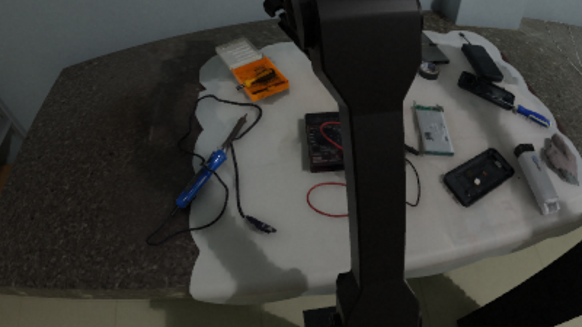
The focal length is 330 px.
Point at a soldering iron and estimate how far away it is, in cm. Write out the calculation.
Location: (198, 180)
Opposite edges: (170, 216), (207, 170)
Span in the image = √((207 - 170)² + (216 - 170)²) = 59 px
True span ≈ 9.9 cm
Depth = focal length × true span / span in the image = 330 × 9.9 / 59 = 55.4 cm
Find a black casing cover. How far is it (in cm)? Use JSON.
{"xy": [511, 98], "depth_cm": 61.4}
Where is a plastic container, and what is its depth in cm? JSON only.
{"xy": [234, 61], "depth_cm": 75.5}
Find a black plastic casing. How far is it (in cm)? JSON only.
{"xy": [466, 192], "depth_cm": 48.7}
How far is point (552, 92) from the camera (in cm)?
62.5
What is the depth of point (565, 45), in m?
0.764
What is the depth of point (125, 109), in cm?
69.8
